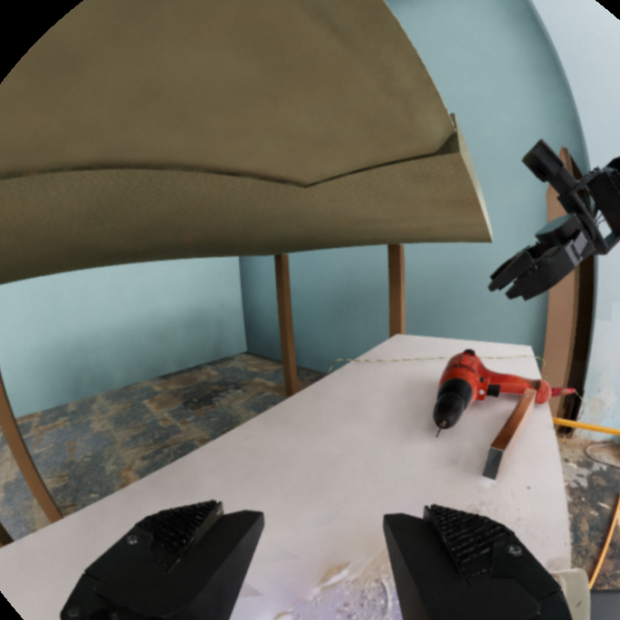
The arm brings its fingertips to the red black drill seen at (453,386) by translating the gripper 7.0 inches to the right, 1.7 inches up and 11.2 inches forward.
Measured against the claw, the long copper-brown bar seen at (514,423) lies right.
Compared with the jaws, point (587,242) is off to the right.
To touch point (262,156), the robot must shift its gripper 2.5 inches to the left, 10.3 inches up and 3.0 inches forward.
From the hand's current position, point (343,152) is to the right.
